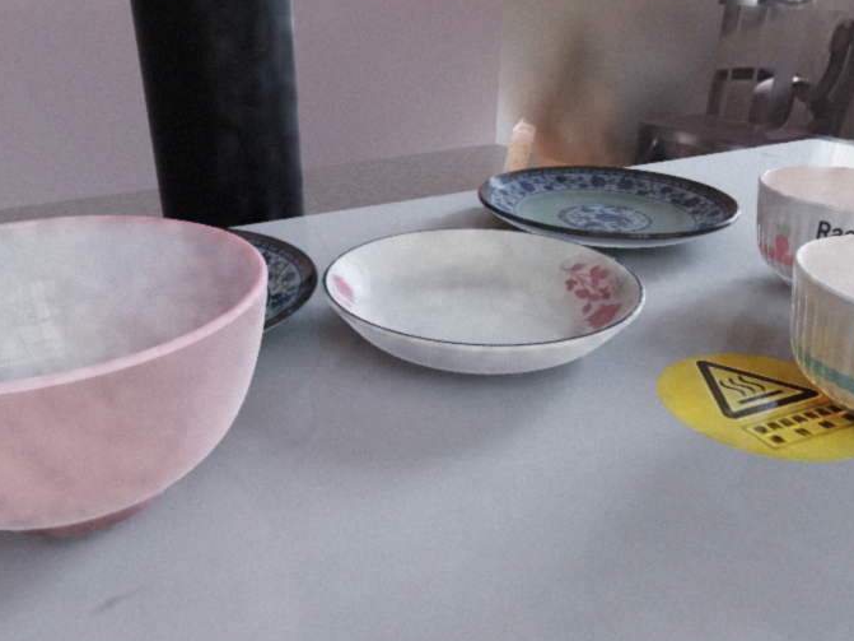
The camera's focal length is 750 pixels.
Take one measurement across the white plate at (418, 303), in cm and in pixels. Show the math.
Physical size ≈ 15.9 cm
Edges: (327, 300), (644, 300)
Apparent size = 644 − 327 = 317 px
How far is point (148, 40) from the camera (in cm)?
71.0
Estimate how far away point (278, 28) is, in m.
0.727
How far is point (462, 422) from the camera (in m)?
0.329
